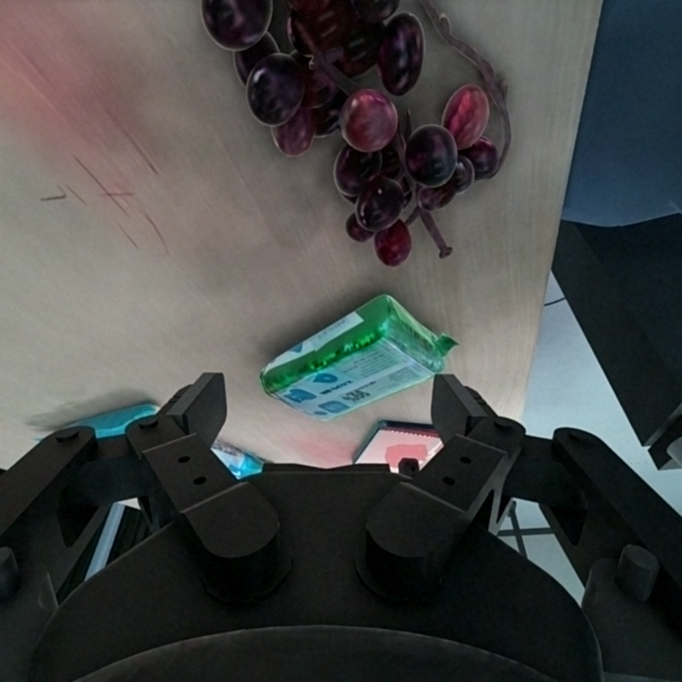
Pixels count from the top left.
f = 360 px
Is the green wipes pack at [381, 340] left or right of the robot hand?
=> right
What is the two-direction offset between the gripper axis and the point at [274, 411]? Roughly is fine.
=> 6 cm left, 11 cm down
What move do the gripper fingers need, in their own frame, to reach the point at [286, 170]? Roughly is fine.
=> 2 cm left, 9 cm up, 4 cm forward
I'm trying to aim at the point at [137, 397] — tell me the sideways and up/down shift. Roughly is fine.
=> 19 cm left, 9 cm down
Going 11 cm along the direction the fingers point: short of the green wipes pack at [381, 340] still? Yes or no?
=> no
